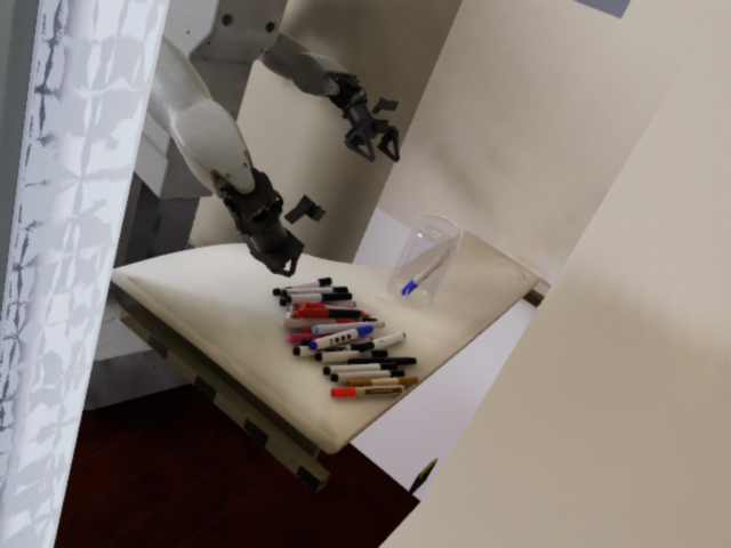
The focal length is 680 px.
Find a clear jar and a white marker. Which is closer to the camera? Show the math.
Clear jar: pixel (442, 241), depth ≈ 128.3 cm
White marker: pixel (370, 367), depth ≈ 112.8 cm
Depths: 112.8 < 128.3
Closer to the camera: white marker
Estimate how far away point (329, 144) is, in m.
2.010
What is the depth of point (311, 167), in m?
2.068
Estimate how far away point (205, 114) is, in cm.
103.4
